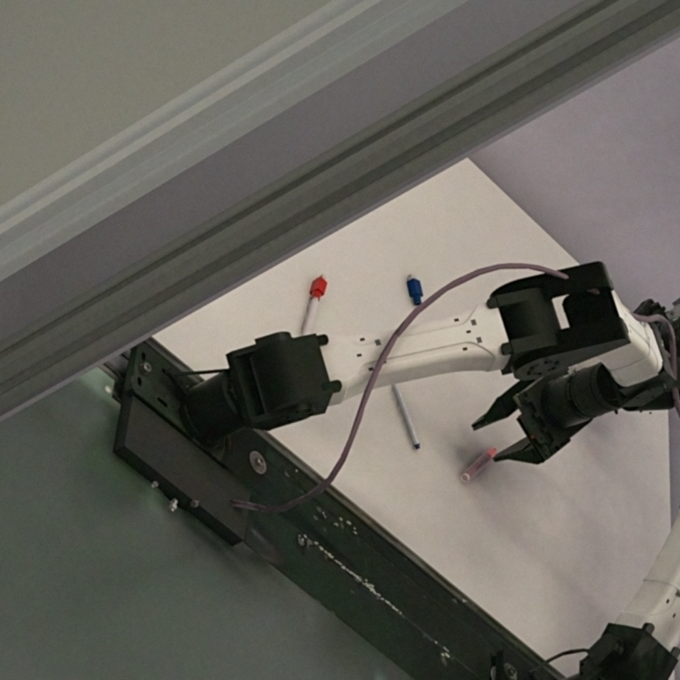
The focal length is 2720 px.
<question>What's the distance from my viewpoint to the white pen located at (397, 393)? No need to be exact.</question>
<answer>about 3.2 meters</answer>
<question>How far into the scene is the surface at (202, 520), counting from the camera? No need to be exact.</question>
<answer>about 2.8 meters</answer>
<question>Range to the surface at (317, 534)? No need to be exact.</question>
<answer>about 2.9 meters</answer>
<question>How much distance separates the camera from the surface at (319, 158)? No need to be exact.</question>
<answer>about 2.2 meters</answer>
<question>Calculate the distance from the surface at (202, 520) to the surface at (319, 158). No need to be exact.</question>
<answer>about 0.6 meters</answer>
<question>What's the as-the-crow-flies distance from the white pen located at (397, 393) to the surface at (143, 327)? No need to be exact.</question>
<answer>about 0.9 meters</answer>
